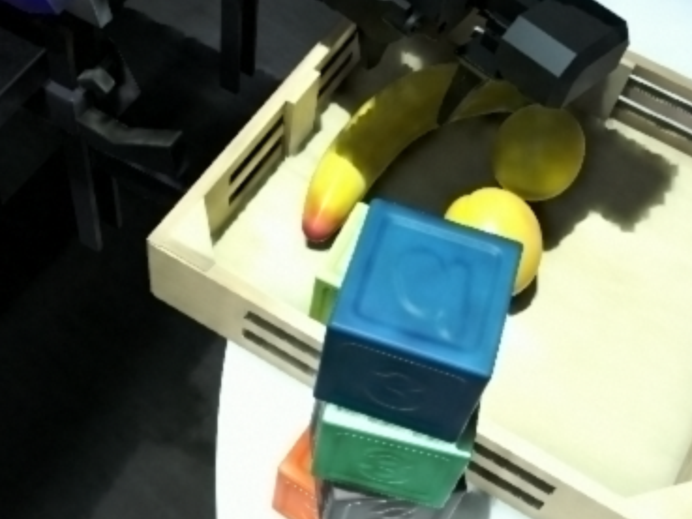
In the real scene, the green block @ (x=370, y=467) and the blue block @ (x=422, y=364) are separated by 80 mm, point to point.
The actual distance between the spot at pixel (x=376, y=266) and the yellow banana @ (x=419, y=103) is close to 295 mm.
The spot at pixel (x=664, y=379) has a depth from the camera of 560 mm.
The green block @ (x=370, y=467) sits 378 mm from the camera.
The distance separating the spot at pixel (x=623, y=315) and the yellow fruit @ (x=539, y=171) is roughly 94 mm.
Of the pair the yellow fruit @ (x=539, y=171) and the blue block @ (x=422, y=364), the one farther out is the yellow fruit.
